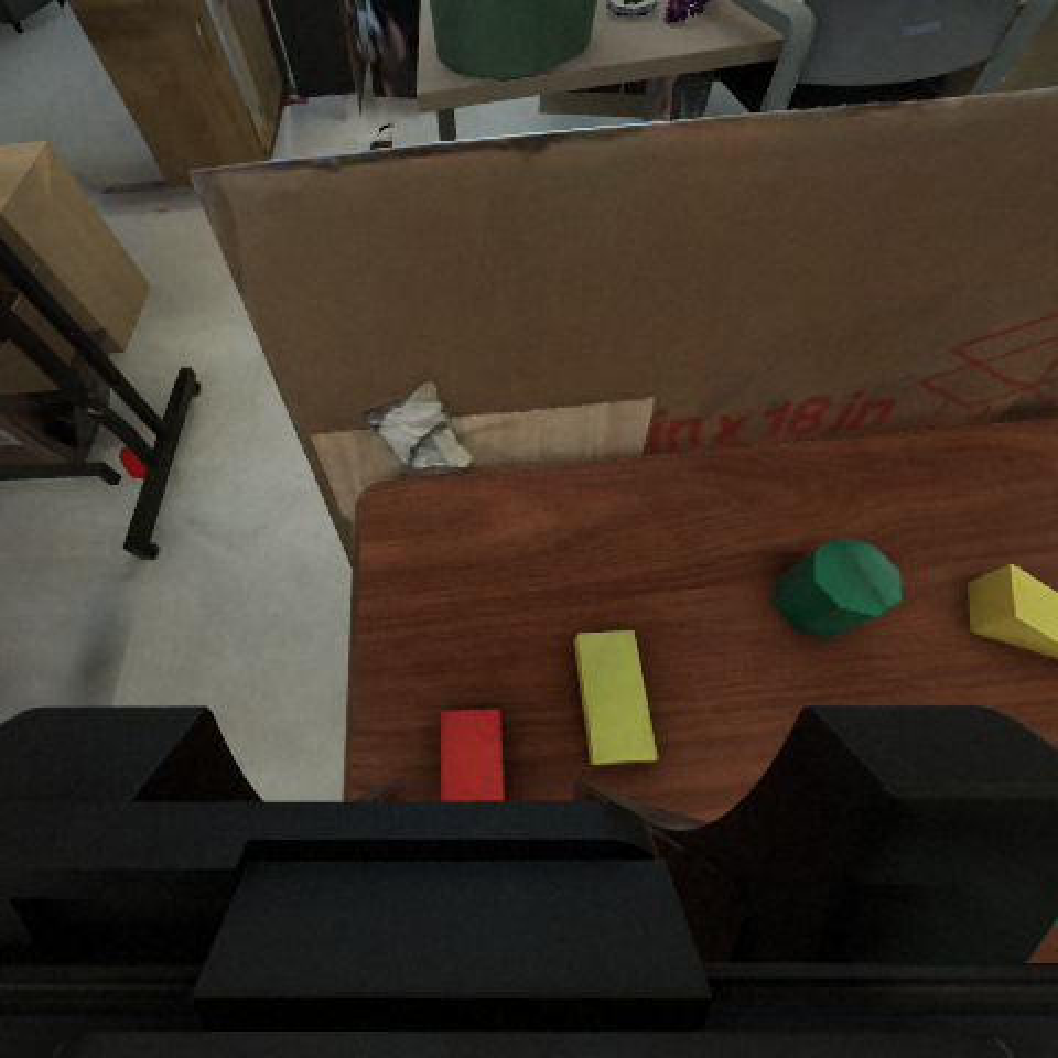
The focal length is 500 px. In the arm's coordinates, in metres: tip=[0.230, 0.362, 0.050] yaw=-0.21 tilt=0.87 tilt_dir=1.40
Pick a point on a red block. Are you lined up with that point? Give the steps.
Red block: at (470, 774)
Spot straight below the gripper: (494, 790)
Gap right in the image ≈ -0.011 m
Gap up in the image ≈ 0.007 m
Image right, in the arm's axes = (cos(yaw), sin(yaw)) = (cos(-0.21), sin(-0.21)) = (0.978, -0.208)
Image up, in the arm's axes = (-sin(yaw), cos(yaw)) = (0.208, 0.978)
Move = gap right × image right + gap up × image up = -0.011 × (0.978, -0.208) + 0.007 × (0.208, 0.978) = (-0.009, 0.009) m
Goal = tip + move = (0.230, 0.362) + (-0.009, 0.009) = (0.221, 0.371) m
Distance to move = √((-0.009)² + 0.009²) = 0.013 m
Lined up (within 0.02 m)? 0.013 < 0.02, so yes
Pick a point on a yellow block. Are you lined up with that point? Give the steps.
Yellow block: at (607, 710)
Spot straight below the gripper: (494, 790)
Gap right in the image ≈ 0.054 m
Gap up in the image ≈ 0.034 m
Image right, in the arm's axes = (cos(yaw), sin(yaw)) = (cos(-0.21), sin(-0.21)) = (0.978, -0.208)
Image up, in the arm's axes = (-sin(yaw), cos(yaw)) = (0.208, 0.978)
Move = gap right × image right + gap up × image up = 0.054 × (0.978, -0.208) + 0.034 × (0.208, 0.978) = (0.060, 0.022) m
Goal = tip + move = (0.230, 0.362) + (0.060, 0.022) = (0.290, 0.384) m
Distance to move = √(0.060² + 0.022²) = 0.064 m
Lined up (within 0.02 m)? 0.064 ≥ 0.02, so no
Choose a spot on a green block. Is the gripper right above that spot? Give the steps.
Green block: at (832, 587)
Spot straight below the gripper: (494, 790)
Gap right in the image ≈ 0.160 m
Gap up in the image ≈ 0.084 m
Image right, in the arm's axes = (cos(yaw), sin(yaw)) = (cos(-0.21), sin(-0.21)) = (0.978, -0.208)
Image up, in the arm's axes = (-sin(yaw), cos(yaw)) = (0.208, 0.978)
Move = gap right × image right + gap up × image up = 0.160 × (0.978, -0.208) + 0.084 × (0.208, 0.978) = (0.174, 0.049) m
Goal = tip + move = (0.230, 0.362) + (0.174, 0.049) = (0.404, 0.411) m
Distance to move = √(0.174² + 0.049²) = 0.181 m
Lined up (within 0.02 m)? 0.181 ≥ 0.02, so no
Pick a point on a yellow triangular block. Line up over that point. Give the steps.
Yellow triangular block: at (1039, 609)
Spot straight below the gripper: (494, 790)
Gap right in the image ≈ 0.267 m
Gap up in the image ≈ 0.077 m
Image right, in the arm's axes = (cos(yaw), sin(yaw)) = (cos(-0.21), sin(-0.21)) = (0.978, -0.208)
Image up, in the arm's axes = (-sin(yaw), cos(yaw)) = (0.208, 0.978)
Move = gap right × image right + gap up × image up = 0.267 × (0.978, -0.208) + 0.077 × (0.208, 0.978) = (0.277, 0.020) m
Goal = tip + move = (0.230, 0.362) + (0.277, 0.020) = (0.507, 0.382) m
Distance to move = √(0.277² + 0.020²) = 0.278 m
Lined up before moving (within 0.02 m)? 0.278 ≥ 0.02, so no
